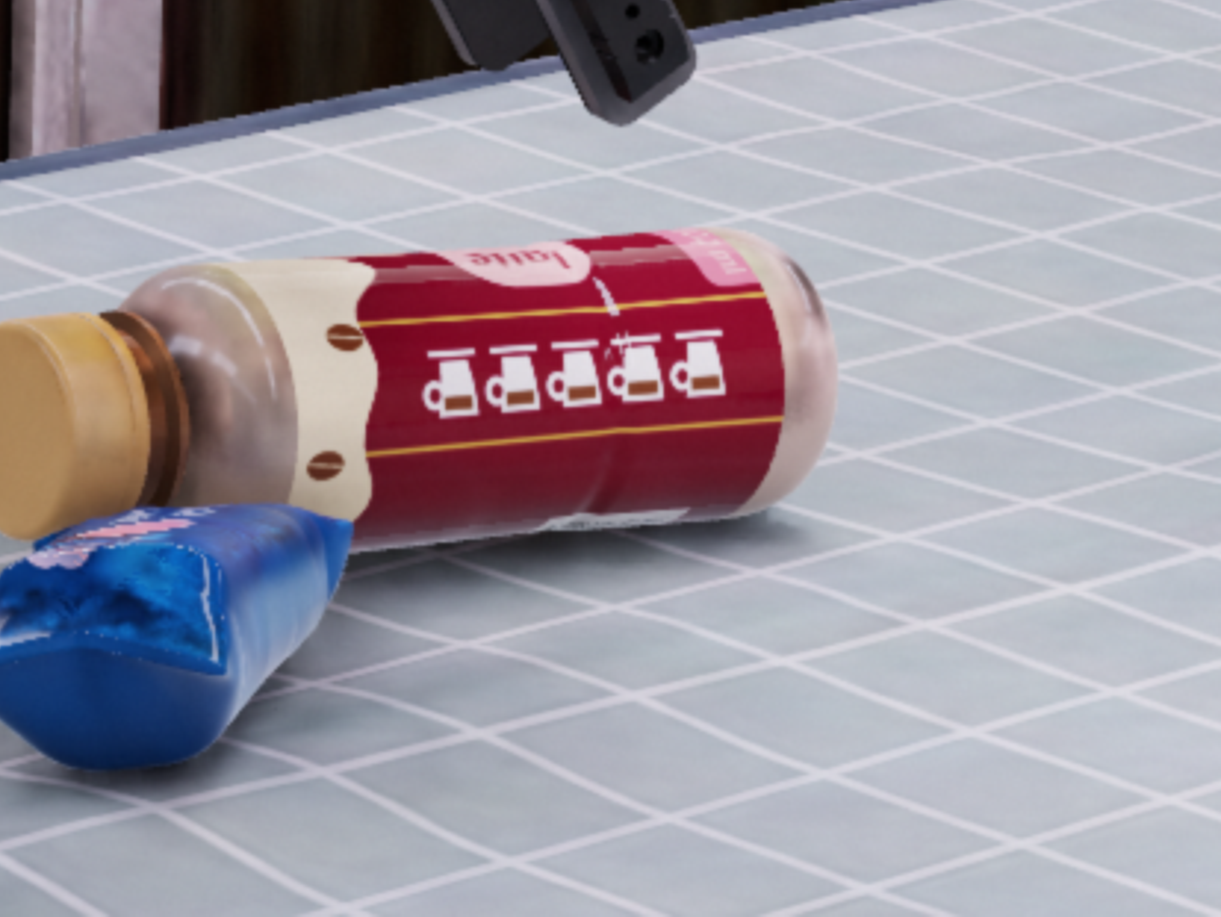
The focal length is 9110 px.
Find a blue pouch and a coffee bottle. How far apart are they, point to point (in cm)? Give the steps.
Blue pouch: at (128, 602), depth ≈ 153.8 cm
Coffee bottle: at (517, 408), depth ≈ 167.4 cm
Difference across the image ≈ 7.0 cm
Depth difference = 167.4 - 153.8 = 13.6 cm
Total distance = sqrt(difference across the image^2 + depth difference^2) = sqrt(7.0^2 + 13.6^2) = 15.3 cm
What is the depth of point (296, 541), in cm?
160.6
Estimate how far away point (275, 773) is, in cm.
155.9
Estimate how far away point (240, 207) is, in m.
1.948
